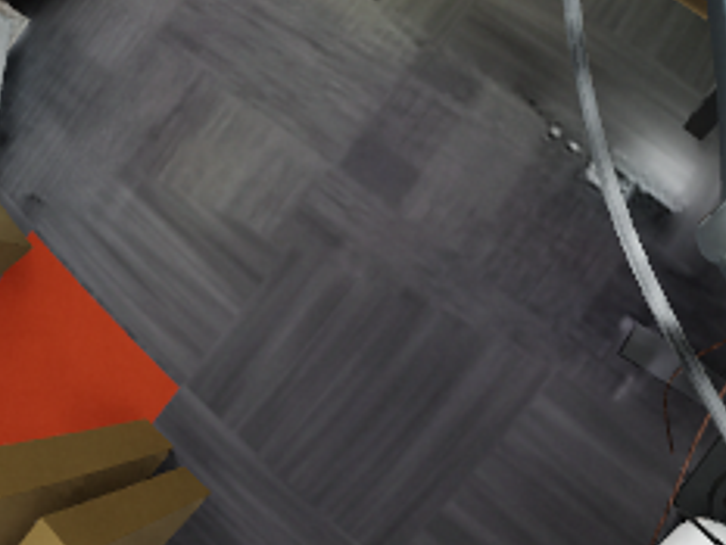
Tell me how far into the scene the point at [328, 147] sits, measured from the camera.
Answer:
The point at [328, 147] sits about 137 cm away.
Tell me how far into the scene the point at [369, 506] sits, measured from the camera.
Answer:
The point at [369, 506] sits about 127 cm away.
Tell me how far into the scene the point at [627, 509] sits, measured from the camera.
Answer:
The point at [627, 509] sits about 116 cm away.
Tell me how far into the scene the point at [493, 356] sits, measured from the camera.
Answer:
The point at [493, 356] sits about 125 cm away.
